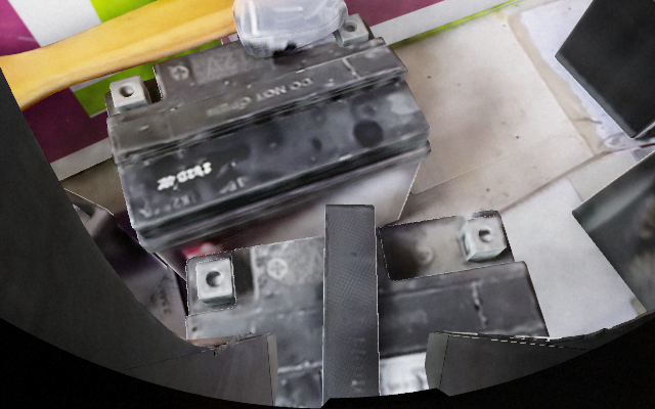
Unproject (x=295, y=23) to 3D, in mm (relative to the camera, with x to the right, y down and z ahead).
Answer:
(-12, -68, 186)

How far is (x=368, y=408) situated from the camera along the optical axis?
0.02 meters

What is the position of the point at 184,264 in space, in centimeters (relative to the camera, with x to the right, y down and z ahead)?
(-6.0, 2.5, 20.6)

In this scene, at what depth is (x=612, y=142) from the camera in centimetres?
27.8

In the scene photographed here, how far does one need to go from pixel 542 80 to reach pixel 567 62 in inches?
0.67

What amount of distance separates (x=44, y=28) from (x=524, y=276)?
7.70 inches

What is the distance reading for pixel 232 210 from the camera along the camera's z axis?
7.09 inches

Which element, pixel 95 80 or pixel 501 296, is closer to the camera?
pixel 501 296

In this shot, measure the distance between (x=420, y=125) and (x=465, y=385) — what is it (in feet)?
0.36

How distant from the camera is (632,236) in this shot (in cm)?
22.9

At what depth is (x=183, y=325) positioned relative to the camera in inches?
9.45

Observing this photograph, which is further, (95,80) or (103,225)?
(95,80)

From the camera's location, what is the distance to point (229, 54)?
0.634 feet

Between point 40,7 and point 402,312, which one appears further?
point 40,7

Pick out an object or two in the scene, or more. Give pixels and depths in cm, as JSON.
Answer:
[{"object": "dark grey strip", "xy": [345, 275], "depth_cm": 15.3}]

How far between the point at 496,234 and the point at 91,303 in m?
0.15

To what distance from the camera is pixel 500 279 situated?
15.9 cm

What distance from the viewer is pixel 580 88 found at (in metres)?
0.29
